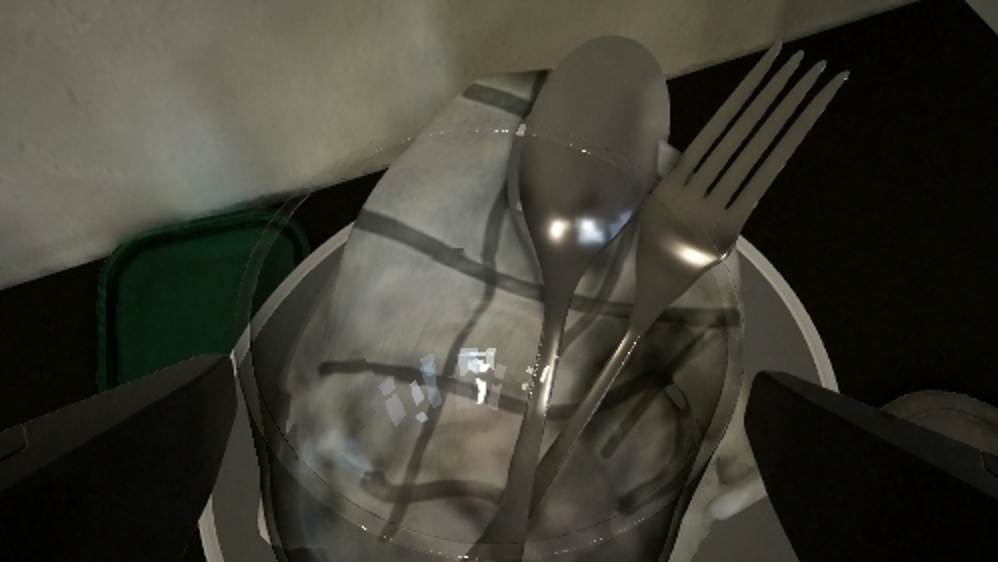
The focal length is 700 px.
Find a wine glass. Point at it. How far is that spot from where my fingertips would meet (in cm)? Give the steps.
Where the fingertips would meet: pixel (494, 393), depth ≈ 11.4 cm
Wine glass: pixel (455, 317), depth ≈ 18.1 cm
Forward = object depth - fingertip depth = 18.1 - 11.4 = 6.7 cm
Right of the fingertips ≈ -0.8 cm
Down from the fingertips ≈ -1.7 cm
Straight-line distance = √(forward² + right² + down²) = √(6.7² + (-0.8)² + (-1.7)²) = 7.0 cm
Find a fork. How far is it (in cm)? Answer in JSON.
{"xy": [727, 229], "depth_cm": 15.5}
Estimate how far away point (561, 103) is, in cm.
16.5
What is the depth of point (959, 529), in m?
0.07
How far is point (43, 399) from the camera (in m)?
0.28
